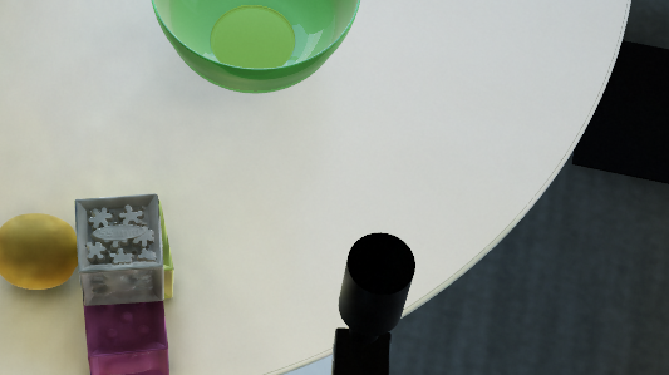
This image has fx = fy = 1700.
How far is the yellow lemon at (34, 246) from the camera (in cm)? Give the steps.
Physical span ≈ 5.3 cm
Opposite edges: (34, 213), (34, 289)
Span in the image = 289 - 213 = 76 px
Distance = focal length × physical span / span in the image = 1700 × 5.3 / 76 = 118.6 cm
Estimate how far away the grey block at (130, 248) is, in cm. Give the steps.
Physical span ≈ 5.4 cm
Opposite edges: (77, 252), (161, 246)
Span in the image = √((161 - 77)² + (252 - 246)²) = 84 px
Distance = focal length × physical span / span in the image = 1700 × 5.4 / 84 = 109.3 cm
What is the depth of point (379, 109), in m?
1.280
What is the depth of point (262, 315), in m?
1.198
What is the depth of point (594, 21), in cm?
132.1
